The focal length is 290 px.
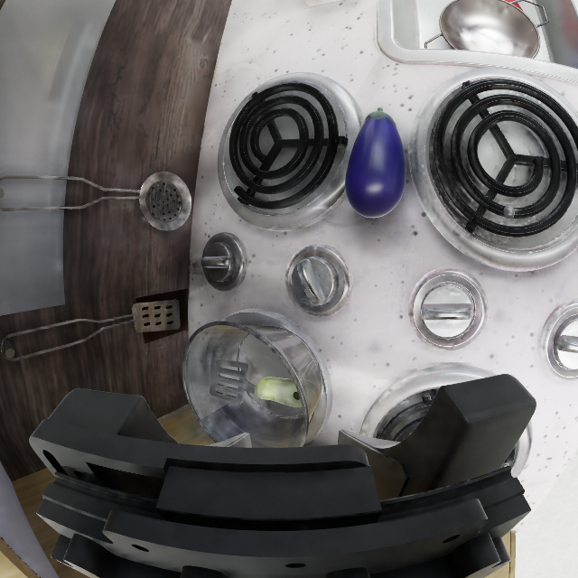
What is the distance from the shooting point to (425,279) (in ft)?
0.56

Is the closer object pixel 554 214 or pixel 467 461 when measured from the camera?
pixel 467 461

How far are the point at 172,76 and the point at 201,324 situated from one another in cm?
24.8

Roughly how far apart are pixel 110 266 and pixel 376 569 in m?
0.25

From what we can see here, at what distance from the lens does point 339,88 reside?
175 mm

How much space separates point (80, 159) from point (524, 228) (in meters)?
0.29

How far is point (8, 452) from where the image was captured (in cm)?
13.4

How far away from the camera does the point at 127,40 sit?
0.514 feet

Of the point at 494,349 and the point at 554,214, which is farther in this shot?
the point at 494,349

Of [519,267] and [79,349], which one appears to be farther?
[79,349]

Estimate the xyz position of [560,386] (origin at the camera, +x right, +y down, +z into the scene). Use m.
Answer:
(0.180, 0.064, 0.128)

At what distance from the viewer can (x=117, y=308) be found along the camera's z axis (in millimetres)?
225

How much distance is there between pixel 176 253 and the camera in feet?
0.89

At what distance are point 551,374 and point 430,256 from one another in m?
0.12

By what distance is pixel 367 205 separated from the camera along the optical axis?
0.514ft

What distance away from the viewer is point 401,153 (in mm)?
150

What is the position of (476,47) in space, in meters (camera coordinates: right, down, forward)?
(0.174, -0.224, 0.167)

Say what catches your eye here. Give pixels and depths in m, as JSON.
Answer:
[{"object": "metal slotted spatula", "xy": [137, 319], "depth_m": 0.231}, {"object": "silver round skimmer", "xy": [184, 203], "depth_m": 0.248}, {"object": "purple eggplant", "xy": [380, 180], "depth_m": 0.148}]
